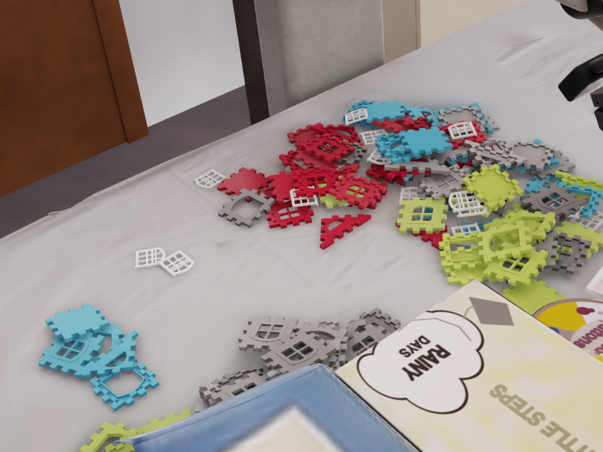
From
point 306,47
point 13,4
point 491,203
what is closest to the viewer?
point 491,203

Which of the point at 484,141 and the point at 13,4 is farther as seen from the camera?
the point at 13,4

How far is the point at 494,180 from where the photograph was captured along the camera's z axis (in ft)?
3.46

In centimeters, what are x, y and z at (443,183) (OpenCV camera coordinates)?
(16.1, -4.8, 107.1)

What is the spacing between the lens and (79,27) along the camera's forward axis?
8.042 ft

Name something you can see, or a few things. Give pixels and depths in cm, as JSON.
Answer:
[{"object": "green window tile", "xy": [497, 268], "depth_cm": 94.9}, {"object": "green frame tile", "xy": [472, 265], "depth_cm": 96.9}, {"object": "red triangular tile", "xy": [350, 222], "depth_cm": 105.6}]

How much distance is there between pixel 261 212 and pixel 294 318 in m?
0.21

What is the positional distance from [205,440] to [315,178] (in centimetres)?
46.8

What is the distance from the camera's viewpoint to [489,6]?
7.168 ft

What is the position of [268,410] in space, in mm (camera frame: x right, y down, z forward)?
(-25, 141, 724)

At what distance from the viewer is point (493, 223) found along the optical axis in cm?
101.9

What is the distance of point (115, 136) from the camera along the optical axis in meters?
2.67

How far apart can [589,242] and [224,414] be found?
44.6 centimetres

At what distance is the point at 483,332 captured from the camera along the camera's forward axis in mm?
774

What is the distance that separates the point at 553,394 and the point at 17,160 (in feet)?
6.75

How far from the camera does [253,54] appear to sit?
1.47 meters

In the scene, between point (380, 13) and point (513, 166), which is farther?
point (380, 13)

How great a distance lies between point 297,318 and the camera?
2.985 ft
